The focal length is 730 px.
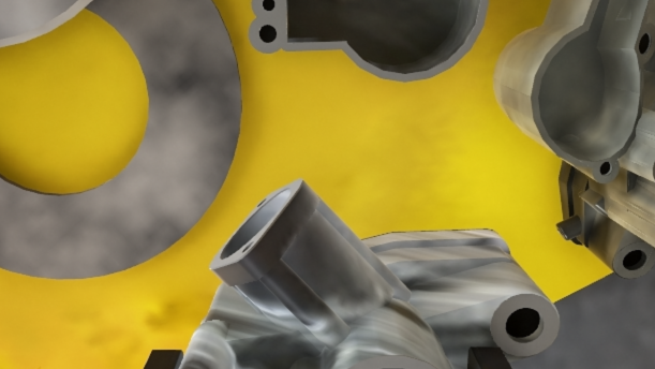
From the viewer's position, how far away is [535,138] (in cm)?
20.1

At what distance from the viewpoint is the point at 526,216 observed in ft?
0.80

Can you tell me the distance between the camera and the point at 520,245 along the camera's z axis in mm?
247

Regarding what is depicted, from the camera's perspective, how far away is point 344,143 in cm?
23.8

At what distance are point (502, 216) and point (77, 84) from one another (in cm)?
14.4

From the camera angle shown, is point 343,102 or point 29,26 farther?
point 343,102

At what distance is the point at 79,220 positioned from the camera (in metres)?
0.24

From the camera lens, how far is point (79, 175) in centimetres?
23.8

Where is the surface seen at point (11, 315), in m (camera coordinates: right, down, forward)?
(-0.109, 0.045, 0.249)

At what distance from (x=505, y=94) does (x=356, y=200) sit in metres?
0.06

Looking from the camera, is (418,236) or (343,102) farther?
(343,102)

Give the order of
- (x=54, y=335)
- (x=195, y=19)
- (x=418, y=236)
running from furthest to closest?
(x=54, y=335) > (x=195, y=19) > (x=418, y=236)

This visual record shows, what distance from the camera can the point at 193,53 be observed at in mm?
225

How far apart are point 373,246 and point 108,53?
4.10 inches

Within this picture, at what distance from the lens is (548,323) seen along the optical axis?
0.17m

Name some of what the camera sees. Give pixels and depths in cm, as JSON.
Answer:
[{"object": "flat grey ring", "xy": [51, 248], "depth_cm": 23.9}]

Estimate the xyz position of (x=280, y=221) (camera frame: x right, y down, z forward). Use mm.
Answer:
(-10, 8, 154)

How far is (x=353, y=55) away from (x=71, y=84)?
0.10 metres
